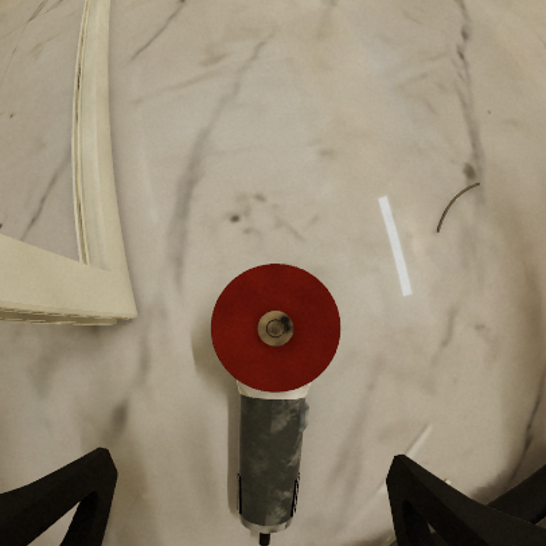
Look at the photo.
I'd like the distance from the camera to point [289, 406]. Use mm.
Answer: 260 mm.
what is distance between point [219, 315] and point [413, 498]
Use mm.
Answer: 195 mm.
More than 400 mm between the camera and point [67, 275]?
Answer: No.
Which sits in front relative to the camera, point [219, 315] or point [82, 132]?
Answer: Point [219, 315].
